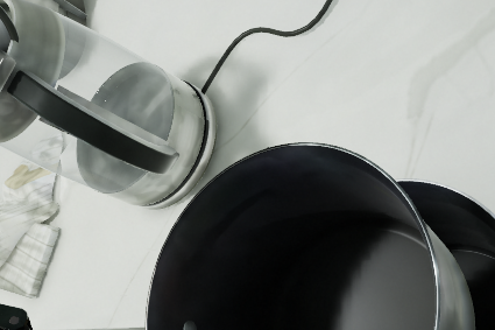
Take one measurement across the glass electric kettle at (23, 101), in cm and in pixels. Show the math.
True size ≈ 13.5 cm
Endpoints: (1, 147), (66, 17)
Size in the image = √((66 - 1)² + (147 - 17)²) = 145 px
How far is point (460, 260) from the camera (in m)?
0.51
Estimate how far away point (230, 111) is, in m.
0.70
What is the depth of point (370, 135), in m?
0.59
